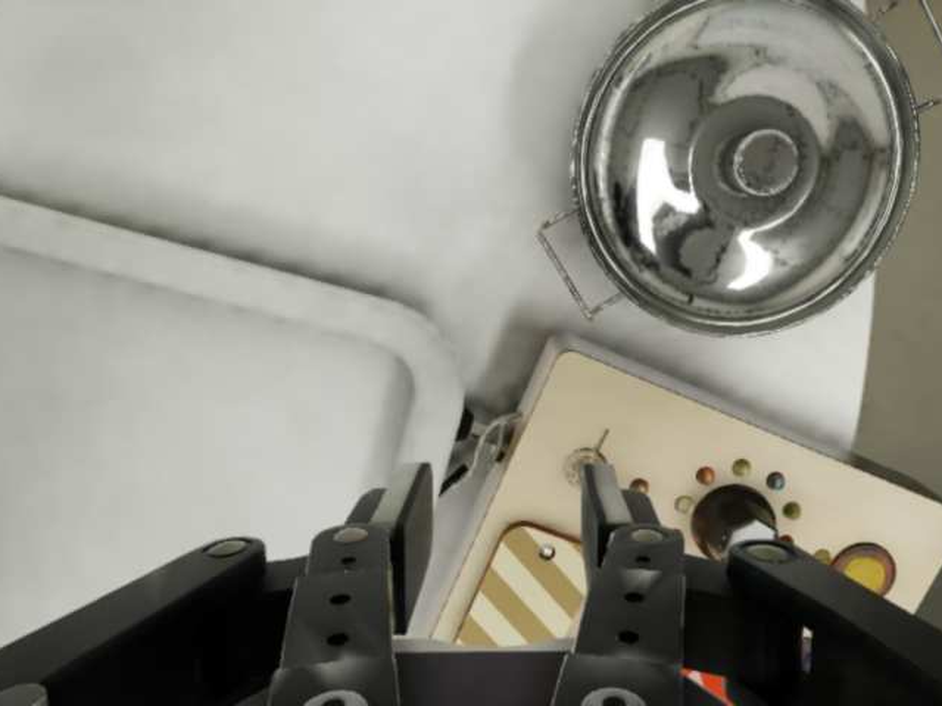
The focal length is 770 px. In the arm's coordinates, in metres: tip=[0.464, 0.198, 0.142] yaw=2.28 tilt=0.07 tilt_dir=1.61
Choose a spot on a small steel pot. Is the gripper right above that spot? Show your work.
Small steel pot: at (826, 305)
Where the gripper would land: (500, 387)
Gap right in the picture: about 0.096 m
Gap up in the picture: about 0.034 m
Picture right, in the arm's axes = (cos(yaw), sin(yaw)) = (cos(2.28), sin(2.28)) = (-0.651, 0.759)
Picture up, in the arm's axes = (-sin(yaw), cos(yaw)) = (-0.759, -0.651)
Move = gap right * picture right + gap up * picture up = 0.096 * (-0.651, 0.759) + 0.034 * (-0.759, -0.651) = (-0.088, 0.051) m
Goal = tip + move = (0.464, 0.198) + (-0.088, 0.051) = (0.376, 0.249) m
Distance to move = sqrt((-0.088)^2 + 0.051^2) = 0.102 m
Lined up (within 0.02 m)? 0.102 >= 0.02, so no
